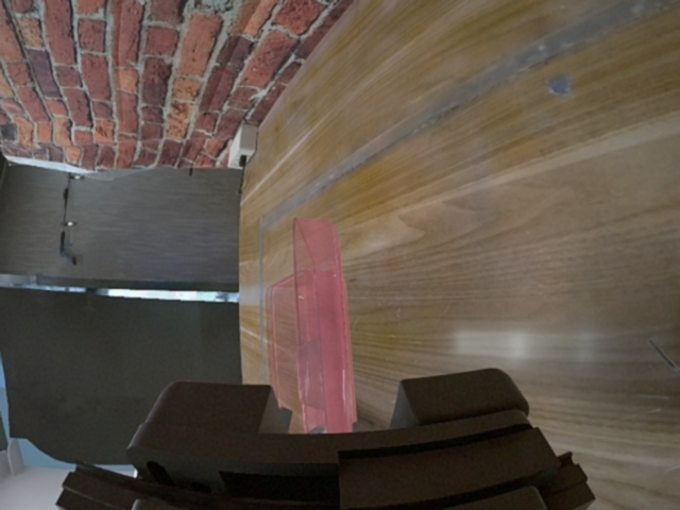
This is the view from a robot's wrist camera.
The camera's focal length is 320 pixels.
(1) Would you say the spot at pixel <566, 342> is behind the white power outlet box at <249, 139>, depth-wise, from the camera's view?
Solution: no
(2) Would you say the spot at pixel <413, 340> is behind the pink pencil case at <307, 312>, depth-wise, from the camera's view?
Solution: yes
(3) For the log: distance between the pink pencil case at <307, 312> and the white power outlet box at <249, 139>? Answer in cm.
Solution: 71.7 cm
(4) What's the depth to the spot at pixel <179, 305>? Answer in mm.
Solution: 1756 mm
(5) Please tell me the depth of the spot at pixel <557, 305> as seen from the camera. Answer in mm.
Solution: 160 mm
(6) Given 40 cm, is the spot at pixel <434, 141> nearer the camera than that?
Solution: yes
